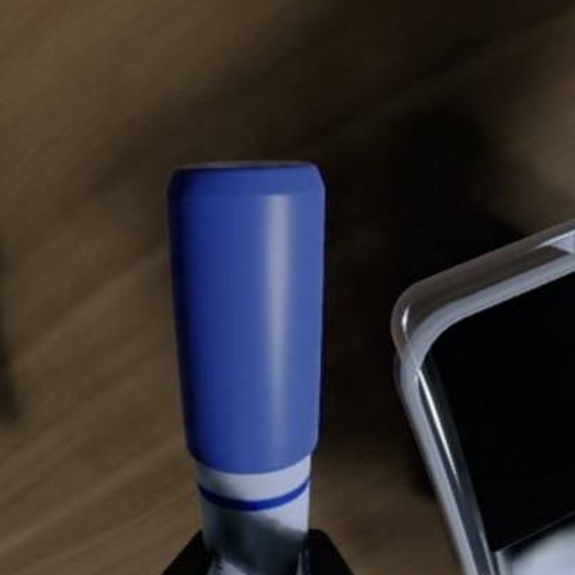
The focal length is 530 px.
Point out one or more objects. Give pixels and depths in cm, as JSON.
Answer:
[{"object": "blue capped marker", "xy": [235, 341], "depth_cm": 6.3}]

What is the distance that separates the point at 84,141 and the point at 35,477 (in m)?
0.154

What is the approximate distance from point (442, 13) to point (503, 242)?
93 millimetres

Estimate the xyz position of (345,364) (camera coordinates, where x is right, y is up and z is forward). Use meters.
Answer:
(0.023, -0.031, 0.211)

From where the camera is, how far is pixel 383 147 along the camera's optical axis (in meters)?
0.194

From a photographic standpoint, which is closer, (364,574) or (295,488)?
(295,488)

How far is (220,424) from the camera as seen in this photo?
0.218 ft

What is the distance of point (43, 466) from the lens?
21.9cm

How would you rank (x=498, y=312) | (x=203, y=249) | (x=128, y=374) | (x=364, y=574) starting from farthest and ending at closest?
(x=364, y=574) > (x=128, y=374) > (x=498, y=312) > (x=203, y=249)

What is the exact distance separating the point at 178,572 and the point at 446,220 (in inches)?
6.55

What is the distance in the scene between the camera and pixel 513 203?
0.198m

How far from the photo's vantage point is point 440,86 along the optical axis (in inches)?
7.43

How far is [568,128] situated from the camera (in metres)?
0.192

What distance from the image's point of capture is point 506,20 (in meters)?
0.183

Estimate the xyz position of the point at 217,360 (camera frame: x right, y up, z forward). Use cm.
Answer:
(-0.8, -0.9, 6.4)

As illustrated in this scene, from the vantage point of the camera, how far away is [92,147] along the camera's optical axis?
0.191 meters

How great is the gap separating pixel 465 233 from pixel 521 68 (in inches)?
2.85

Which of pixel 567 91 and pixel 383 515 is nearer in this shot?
pixel 567 91
